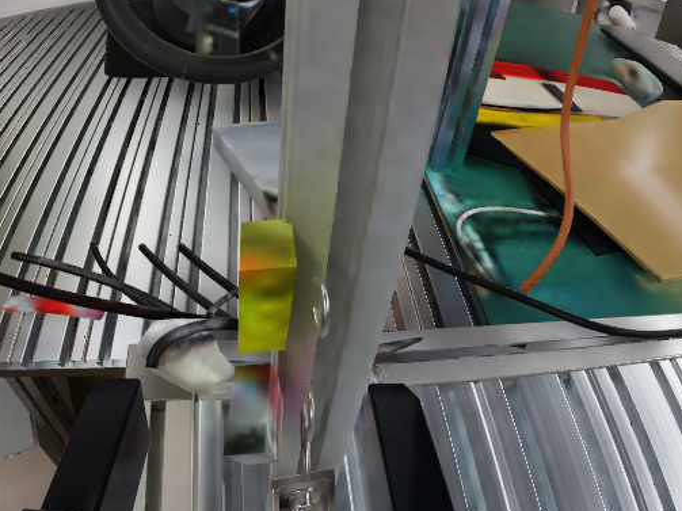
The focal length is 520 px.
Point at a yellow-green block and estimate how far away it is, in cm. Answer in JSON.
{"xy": [261, 285], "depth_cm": 10.7}
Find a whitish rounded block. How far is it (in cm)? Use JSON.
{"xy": [654, 90], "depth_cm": 65.1}
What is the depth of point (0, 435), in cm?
70.5
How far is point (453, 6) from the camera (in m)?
0.08
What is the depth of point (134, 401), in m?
0.09
